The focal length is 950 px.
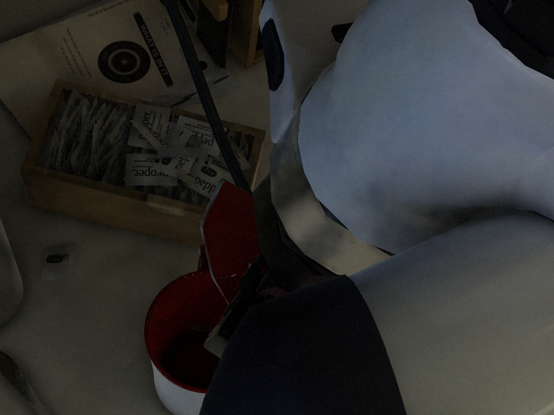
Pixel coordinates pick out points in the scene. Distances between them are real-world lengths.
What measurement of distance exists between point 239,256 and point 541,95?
1.114 feet

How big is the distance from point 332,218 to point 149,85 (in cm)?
54.7

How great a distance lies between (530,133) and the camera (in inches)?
9.72

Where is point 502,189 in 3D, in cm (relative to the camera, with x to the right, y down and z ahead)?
(6.6, -0.5, 27.5)

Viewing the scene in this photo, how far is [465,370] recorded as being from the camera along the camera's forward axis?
0.236 meters

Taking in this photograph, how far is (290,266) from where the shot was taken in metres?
0.426

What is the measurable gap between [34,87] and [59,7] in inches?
3.32

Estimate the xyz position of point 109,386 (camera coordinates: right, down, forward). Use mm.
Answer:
(-130, 139, 748)

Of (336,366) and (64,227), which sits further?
(64,227)

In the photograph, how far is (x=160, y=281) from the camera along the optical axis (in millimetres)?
790

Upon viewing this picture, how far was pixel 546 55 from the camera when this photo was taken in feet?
0.764

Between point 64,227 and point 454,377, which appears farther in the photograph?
point 64,227

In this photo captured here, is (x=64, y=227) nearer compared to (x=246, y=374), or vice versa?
(x=246, y=374)

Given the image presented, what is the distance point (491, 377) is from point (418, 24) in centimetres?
9.6

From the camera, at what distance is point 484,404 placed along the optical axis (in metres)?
0.233

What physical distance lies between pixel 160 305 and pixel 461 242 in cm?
42.9

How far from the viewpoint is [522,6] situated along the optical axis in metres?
0.235

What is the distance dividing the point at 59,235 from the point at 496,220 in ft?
1.883

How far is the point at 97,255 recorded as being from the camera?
0.794 m

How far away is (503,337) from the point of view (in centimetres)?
24.2

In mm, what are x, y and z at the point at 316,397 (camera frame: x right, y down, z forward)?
(10, 46, 228)
